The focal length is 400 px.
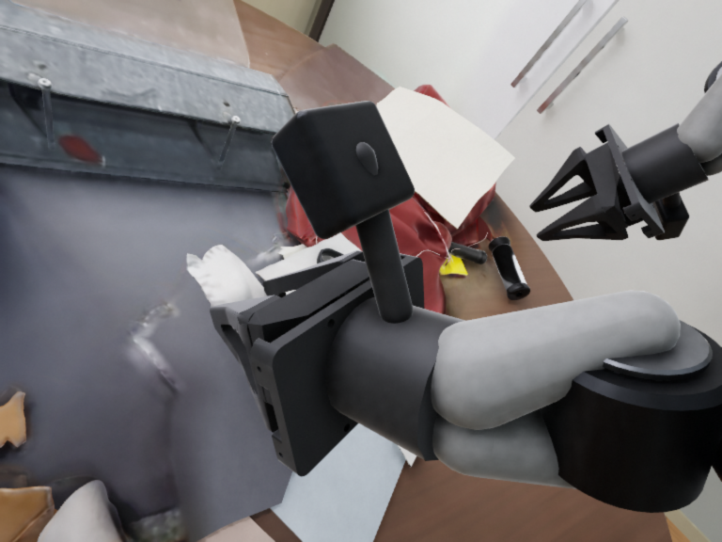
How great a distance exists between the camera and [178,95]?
13.25 inches

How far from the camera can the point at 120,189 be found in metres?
0.327

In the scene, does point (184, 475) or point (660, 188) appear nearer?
point (184, 475)

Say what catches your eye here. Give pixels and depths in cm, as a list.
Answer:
- black white cylinder (506,263): 50.5 cm

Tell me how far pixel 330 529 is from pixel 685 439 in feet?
0.715

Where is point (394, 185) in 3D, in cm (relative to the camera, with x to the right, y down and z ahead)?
(1.3, -3.2, 15.0)

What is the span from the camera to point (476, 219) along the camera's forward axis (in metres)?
0.572

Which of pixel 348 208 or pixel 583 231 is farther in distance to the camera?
pixel 583 231

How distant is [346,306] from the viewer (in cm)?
16.9

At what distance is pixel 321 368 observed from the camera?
0.538 ft

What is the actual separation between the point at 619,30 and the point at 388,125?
0.388m

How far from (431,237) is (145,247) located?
0.274 m

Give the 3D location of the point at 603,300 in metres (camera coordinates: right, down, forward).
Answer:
(0.081, 0.010, 0.134)

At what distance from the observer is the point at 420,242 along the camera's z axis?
1.400ft

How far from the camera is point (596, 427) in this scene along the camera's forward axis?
127 mm

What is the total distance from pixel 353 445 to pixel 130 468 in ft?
0.477

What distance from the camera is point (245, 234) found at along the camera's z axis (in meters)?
0.361

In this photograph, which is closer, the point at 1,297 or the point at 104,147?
the point at 1,297
